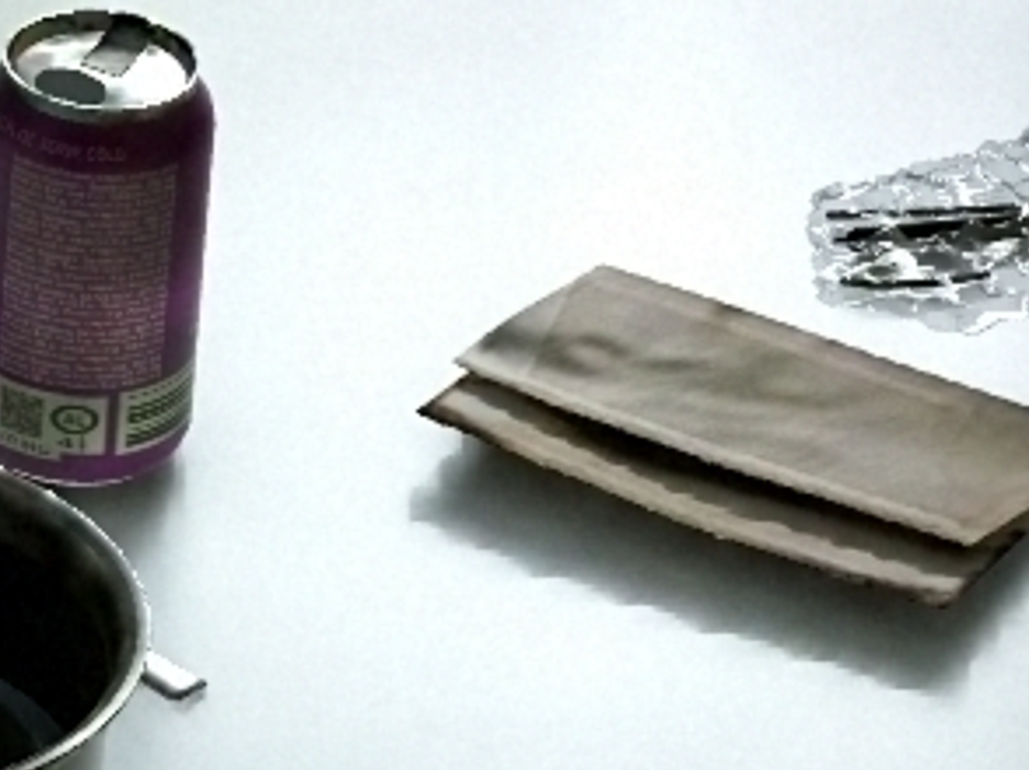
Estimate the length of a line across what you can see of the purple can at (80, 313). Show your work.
True size ≈ 13.1 cm
Opposite edges: (66, 485), (105, 11)
Size in the image = √((105 - 66)² + (485 - 11)²) = 476 px
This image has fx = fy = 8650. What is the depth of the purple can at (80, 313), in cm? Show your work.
Distance from the camera = focal length · true size / size in the image = 8650 · 13.1 / 476 = 238.1 cm
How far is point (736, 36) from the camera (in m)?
2.638
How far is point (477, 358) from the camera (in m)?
2.436
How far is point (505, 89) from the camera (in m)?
2.603
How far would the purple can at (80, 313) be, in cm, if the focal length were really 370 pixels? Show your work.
Distance from the camera = focal length · true size / size in the image = 370 · 13.1 / 476 = 10.2 cm
